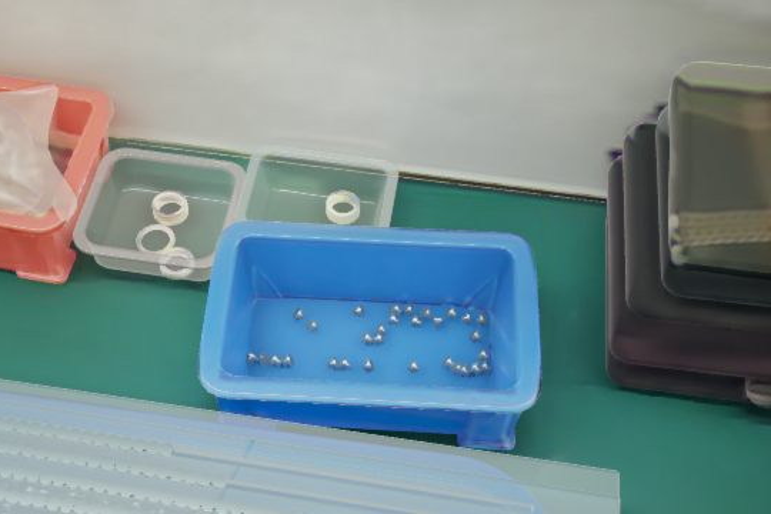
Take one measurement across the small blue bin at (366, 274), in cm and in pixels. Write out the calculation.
Physical size ≈ 15.1 cm
Edge pixels: (204, 322), (539, 343)
Size in pixels = √((539 - 204)² + (343 - 322)²) = 336 px
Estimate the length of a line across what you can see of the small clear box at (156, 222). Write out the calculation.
Physical size ≈ 6.8 cm
Edge pixels: (149, 274), (166, 152)
Size in pixels = √((166 - 149)² + (274 - 152)²) = 123 px
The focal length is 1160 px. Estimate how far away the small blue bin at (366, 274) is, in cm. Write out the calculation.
Distance = focal length × physical size / size in pixels = 1160 × 15.1 / 336 = 52.1 cm
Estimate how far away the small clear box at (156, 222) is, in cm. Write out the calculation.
Distance = focal length × physical size / size in pixels = 1160 × 6.8 / 123 = 64.1 cm
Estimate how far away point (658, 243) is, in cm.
52.1
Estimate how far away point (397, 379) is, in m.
0.560
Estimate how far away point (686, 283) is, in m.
0.490
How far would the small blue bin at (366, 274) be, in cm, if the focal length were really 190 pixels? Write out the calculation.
Distance = focal length × physical size / size in pixels = 190 × 15.1 / 336 = 8.5 cm
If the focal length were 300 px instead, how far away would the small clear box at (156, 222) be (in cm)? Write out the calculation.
Distance = focal length × physical size / size in pixels = 300 × 6.8 / 123 = 16.6 cm
